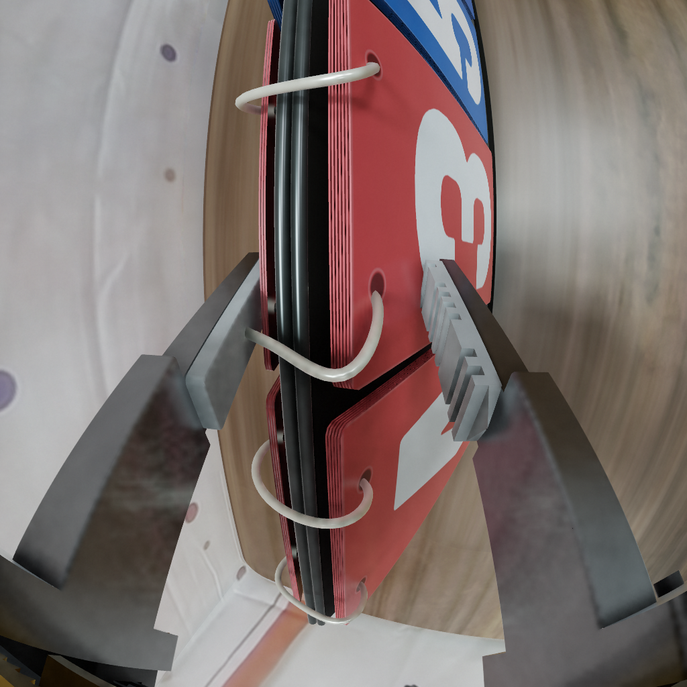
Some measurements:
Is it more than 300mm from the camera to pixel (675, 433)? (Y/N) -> N
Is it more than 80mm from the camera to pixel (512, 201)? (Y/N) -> Y
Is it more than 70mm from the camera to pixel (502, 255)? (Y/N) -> Y
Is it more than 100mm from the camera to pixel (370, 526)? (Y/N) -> N
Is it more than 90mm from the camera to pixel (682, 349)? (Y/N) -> Y
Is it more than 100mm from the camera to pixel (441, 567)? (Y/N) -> Y
